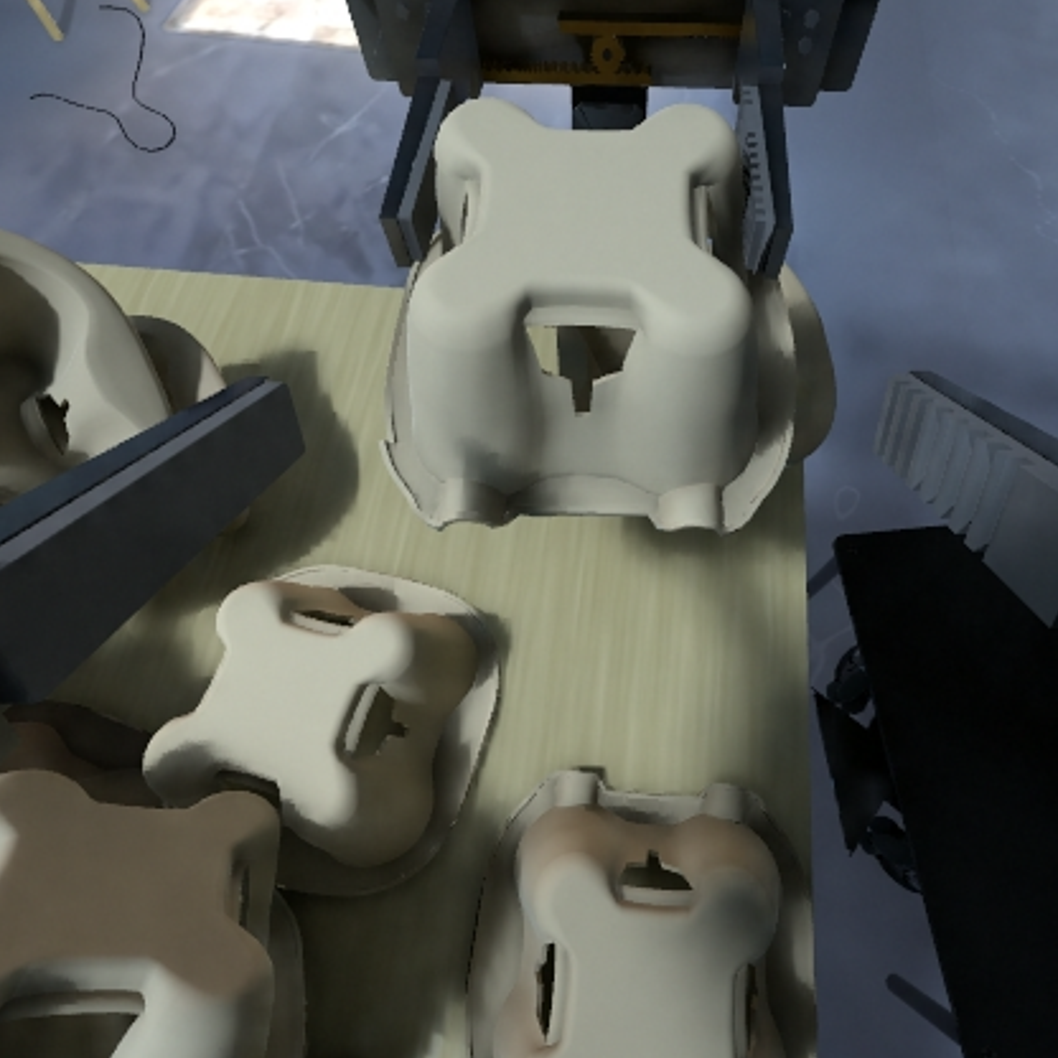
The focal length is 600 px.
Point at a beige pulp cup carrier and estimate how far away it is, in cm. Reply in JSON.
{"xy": [637, 949], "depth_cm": 15.3}
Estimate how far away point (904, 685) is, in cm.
62.7
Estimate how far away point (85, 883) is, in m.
0.120
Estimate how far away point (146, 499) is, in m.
0.062
